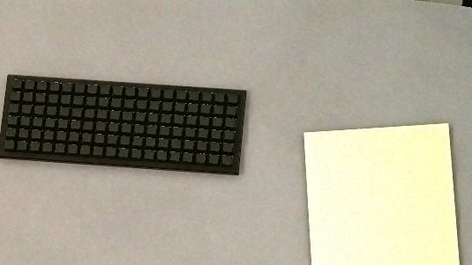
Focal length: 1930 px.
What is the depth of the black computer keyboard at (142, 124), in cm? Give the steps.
True span ≈ 35.8 cm
Edges: (2, 115), (242, 132)
Apparent span = sqrt((242 - 2)^2 + (132 - 115)^2) = 241 px
Distance = focal length * true span / apparent span = 1930 * 35.8 / 241 = 286.7 cm
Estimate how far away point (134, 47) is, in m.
2.90
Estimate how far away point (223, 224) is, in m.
2.82
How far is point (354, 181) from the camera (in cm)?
280.9
